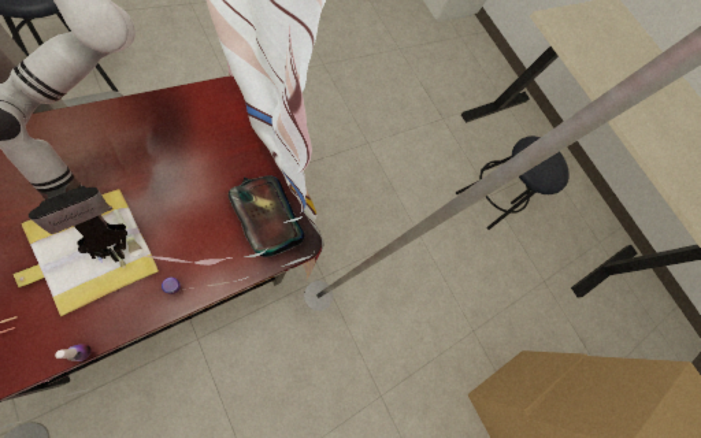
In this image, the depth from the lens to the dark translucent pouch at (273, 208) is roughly 33 in.
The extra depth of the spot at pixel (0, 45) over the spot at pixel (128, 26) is 10 in.
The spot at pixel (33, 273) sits 26 in from the camera.
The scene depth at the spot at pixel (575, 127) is 11 in.
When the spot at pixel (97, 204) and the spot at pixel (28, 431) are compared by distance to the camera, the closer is the spot at pixel (97, 204).
